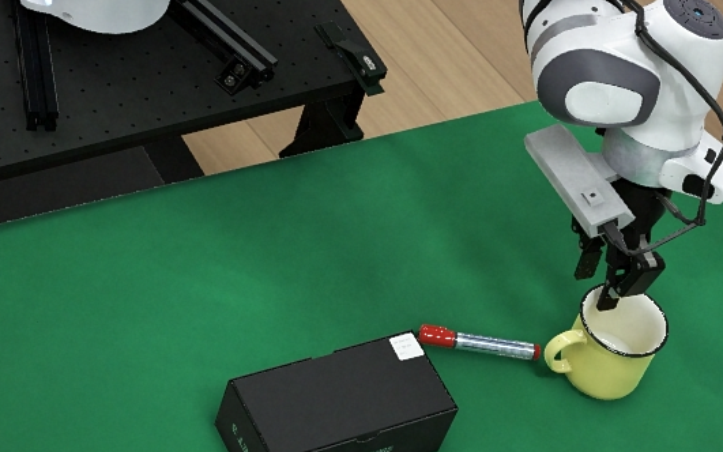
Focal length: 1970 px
The image puts the marker at (460, 342) at a depth of 2.01 m.
The yellow mug at (612, 370) has a depth from the camera of 1.98 m.
Along the camera's viewing axis, the spot at (323, 368) is 1.87 m out.
As far as I can tell, the spot at (282, 70) is 2.16 m from the camera.
The distance between the lens and the spot at (580, 428) is 2.00 m.
